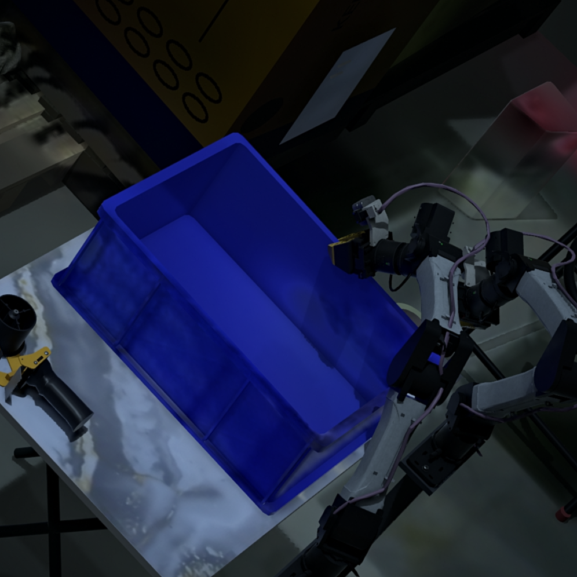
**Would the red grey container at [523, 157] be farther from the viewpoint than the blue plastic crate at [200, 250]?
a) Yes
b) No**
a) Yes

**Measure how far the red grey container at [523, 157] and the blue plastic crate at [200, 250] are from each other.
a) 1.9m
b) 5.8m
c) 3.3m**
a) 1.9m

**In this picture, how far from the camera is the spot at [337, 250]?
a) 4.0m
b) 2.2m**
a) 4.0m

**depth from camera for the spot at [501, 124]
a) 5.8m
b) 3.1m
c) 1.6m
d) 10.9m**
a) 5.8m

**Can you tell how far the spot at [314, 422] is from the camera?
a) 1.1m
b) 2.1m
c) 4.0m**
c) 4.0m

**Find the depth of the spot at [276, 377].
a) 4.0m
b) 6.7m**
a) 4.0m

